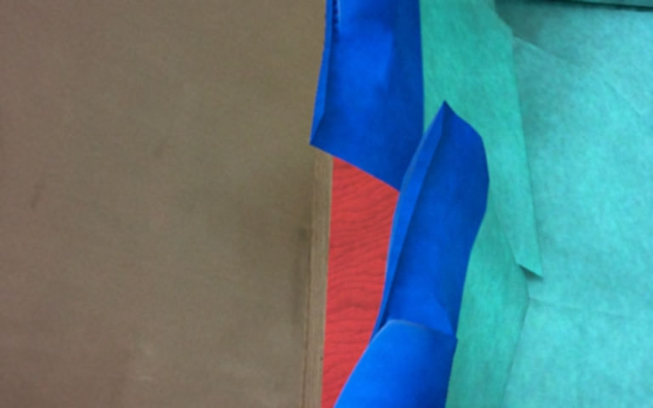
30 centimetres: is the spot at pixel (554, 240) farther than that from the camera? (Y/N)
N
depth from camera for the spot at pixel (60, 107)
about 45.8 centimetres
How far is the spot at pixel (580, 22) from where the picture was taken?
about 23.8 centimetres
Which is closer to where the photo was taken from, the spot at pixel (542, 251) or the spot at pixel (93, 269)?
the spot at pixel (542, 251)
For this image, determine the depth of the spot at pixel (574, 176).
about 20.1 centimetres
